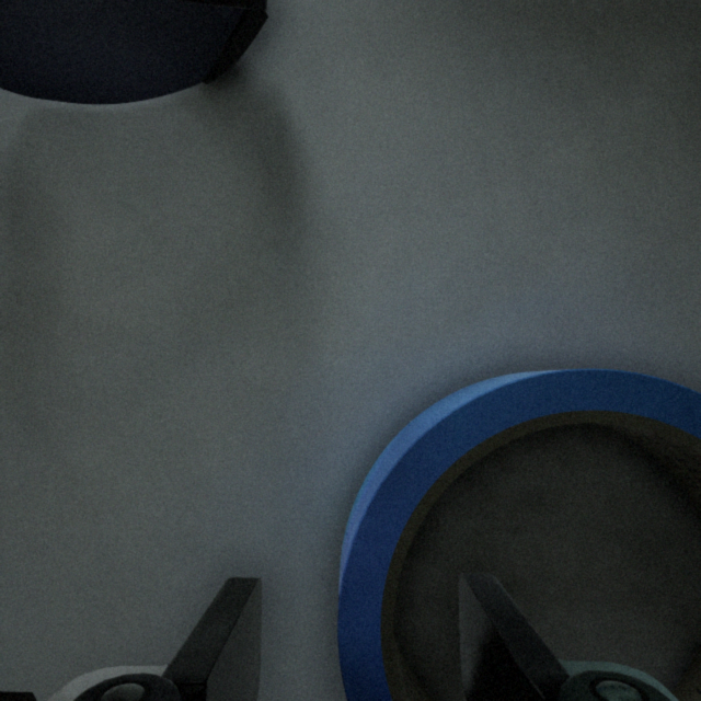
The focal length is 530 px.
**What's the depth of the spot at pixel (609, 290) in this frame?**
127 mm, roughly.

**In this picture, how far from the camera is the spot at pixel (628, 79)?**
Maybe 130 mm.

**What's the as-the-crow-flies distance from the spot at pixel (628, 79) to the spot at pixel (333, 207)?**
It comes to 79 mm.

